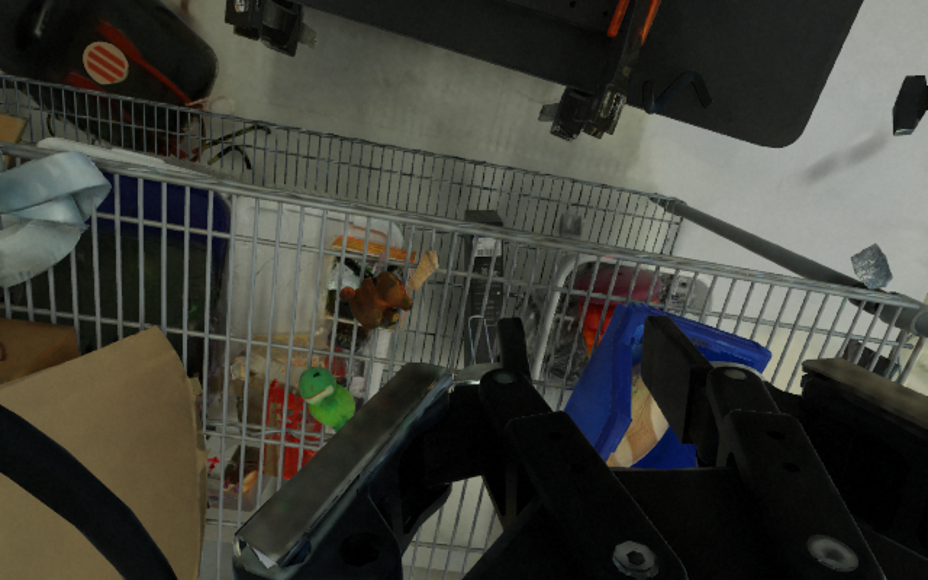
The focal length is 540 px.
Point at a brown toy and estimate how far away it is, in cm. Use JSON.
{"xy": [393, 293], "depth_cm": 48.9}
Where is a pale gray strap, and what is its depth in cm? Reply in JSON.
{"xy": [48, 234], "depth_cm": 47.8}
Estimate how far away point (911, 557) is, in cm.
7.7
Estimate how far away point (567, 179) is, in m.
1.075
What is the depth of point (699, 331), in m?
0.464
